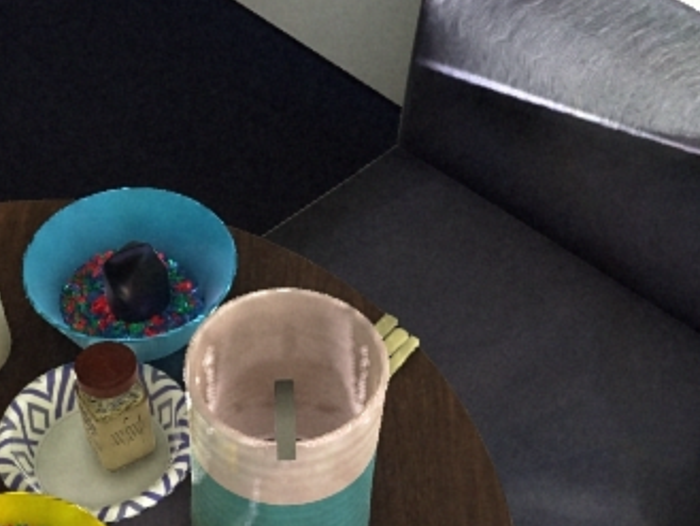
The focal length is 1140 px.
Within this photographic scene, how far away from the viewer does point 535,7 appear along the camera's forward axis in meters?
1.890

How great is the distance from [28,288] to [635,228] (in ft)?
3.902

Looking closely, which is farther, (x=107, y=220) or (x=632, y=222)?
(x=632, y=222)

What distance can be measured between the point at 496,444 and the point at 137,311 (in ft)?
2.894

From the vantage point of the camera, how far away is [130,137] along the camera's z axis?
270.8 centimetres

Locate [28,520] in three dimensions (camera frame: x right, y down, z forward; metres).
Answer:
(-0.226, 0.181, 0.803)

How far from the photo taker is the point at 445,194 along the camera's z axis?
2.092m

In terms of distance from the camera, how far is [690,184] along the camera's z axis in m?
1.758

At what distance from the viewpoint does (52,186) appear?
2579 mm

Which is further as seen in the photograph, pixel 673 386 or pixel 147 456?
pixel 673 386

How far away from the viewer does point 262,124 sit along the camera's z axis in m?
2.771

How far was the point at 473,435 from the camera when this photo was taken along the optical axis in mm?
928

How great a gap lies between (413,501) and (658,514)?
0.873m

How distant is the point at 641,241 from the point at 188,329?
44.76 inches

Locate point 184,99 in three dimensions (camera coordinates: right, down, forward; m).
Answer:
(-0.406, -0.401, 2.817)

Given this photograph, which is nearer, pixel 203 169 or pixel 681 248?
pixel 681 248

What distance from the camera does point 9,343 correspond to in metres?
0.949
